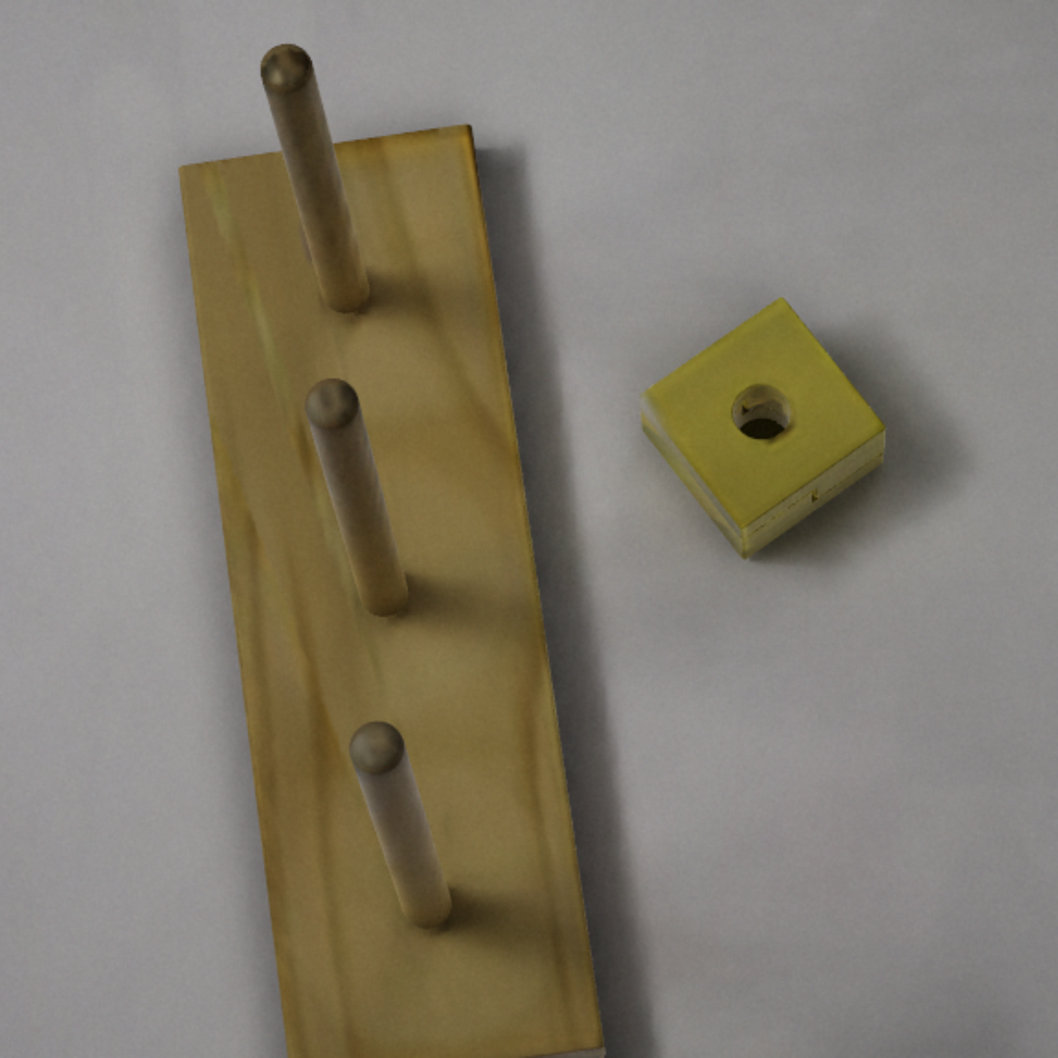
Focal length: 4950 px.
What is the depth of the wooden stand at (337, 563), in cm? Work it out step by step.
Physical size ~ 8.7 cm
Edge pixels: (228, 577), (530, 539)
Apparent size = sqrt((530 - 228)**2 + (577 - 539)**2) = 304 px
Distance = focal length * physical size / apparent size = 4950 * 8.7 / 304 = 141.7 cm
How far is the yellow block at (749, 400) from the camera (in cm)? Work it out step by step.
Physical size ~ 5.3 cm
Edge pixels: (709, 346), (821, 495)
Apparent size = sqrt((821 - 709)**2 + (495 - 346)**2) = 186 px
Distance = focal length * physical size / apparent size = 4950 * 5.3 / 186 = 141.0 cm
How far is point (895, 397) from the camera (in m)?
1.43
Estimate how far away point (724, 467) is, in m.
1.40
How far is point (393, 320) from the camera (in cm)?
142.8
